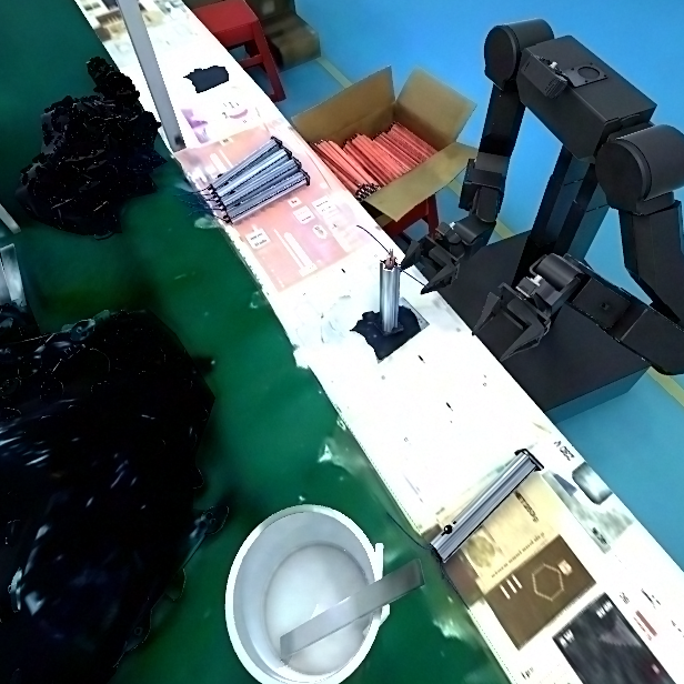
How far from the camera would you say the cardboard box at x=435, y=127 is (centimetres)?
Around 161 cm.
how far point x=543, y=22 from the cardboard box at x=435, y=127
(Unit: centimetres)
Around 61 cm.
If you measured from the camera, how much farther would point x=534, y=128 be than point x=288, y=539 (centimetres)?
Around 156 cm.
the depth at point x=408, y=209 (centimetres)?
Around 144 cm.
